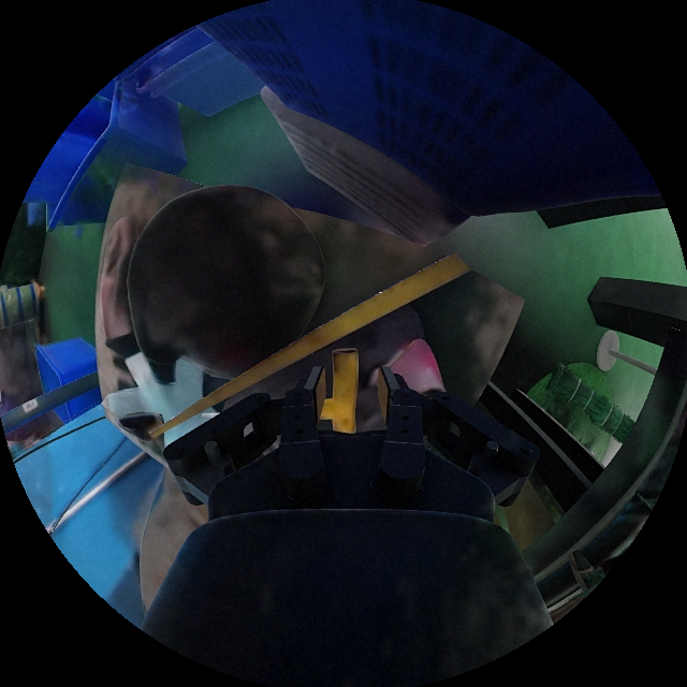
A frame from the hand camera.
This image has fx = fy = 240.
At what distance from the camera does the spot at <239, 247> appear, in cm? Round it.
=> 16 centimeters
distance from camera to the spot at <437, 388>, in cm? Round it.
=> 17 centimeters
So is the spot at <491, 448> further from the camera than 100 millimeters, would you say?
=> no
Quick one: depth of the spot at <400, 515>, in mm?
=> 25 millimeters
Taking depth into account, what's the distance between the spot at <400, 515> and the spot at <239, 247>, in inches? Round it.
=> 7 inches
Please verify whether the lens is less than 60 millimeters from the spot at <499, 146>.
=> no
